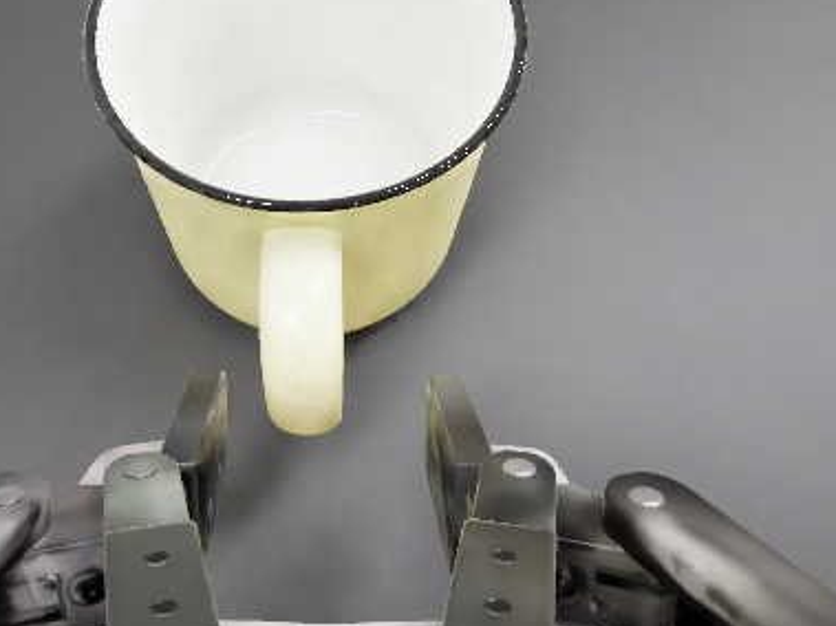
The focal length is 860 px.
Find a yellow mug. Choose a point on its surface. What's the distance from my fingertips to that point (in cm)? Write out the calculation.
Where the fingertips would meet: at (326, 413), depth ≈ 17.6 cm
Yellow mug: at (274, 3), depth ≈ 23.8 cm
Forward = object depth - fingertip depth = 23.8 - 17.6 = 6.2 cm
Right of the fingertips ≈ -1.4 cm
Down from the fingertips ≈ -10.0 cm
Total distance = √(forward² + right² + down²) = √(6.2² + (-1.4)² + (-10.0)²) = 11.8 cm
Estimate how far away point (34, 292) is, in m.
0.25
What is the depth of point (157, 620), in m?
0.09
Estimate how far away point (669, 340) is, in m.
0.24
